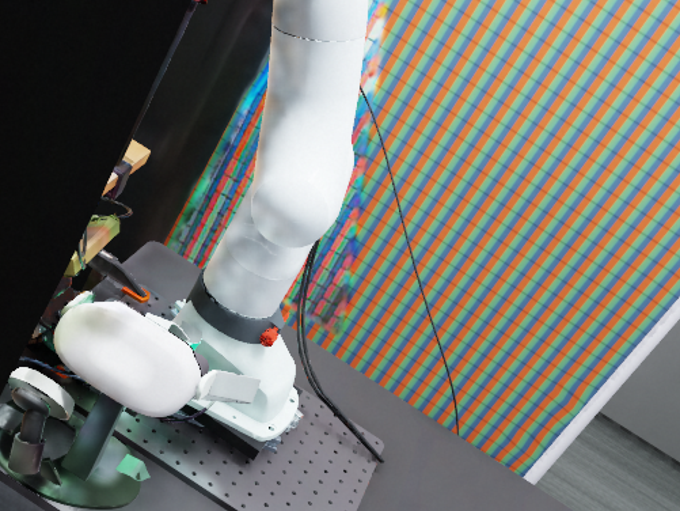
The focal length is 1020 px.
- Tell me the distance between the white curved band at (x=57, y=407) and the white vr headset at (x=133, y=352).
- 0.5 ft
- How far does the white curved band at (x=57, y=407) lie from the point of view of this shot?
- 4.0 ft
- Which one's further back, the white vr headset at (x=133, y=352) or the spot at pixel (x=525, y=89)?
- the spot at pixel (x=525, y=89)
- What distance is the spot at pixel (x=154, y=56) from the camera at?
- 1.8 ft
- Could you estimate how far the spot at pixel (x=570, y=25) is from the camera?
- 6.2 ft
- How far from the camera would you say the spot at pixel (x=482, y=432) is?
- 7.5 ft
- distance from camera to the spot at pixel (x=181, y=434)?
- 4.5 ft
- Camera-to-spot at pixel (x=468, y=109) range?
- 6.5 ft
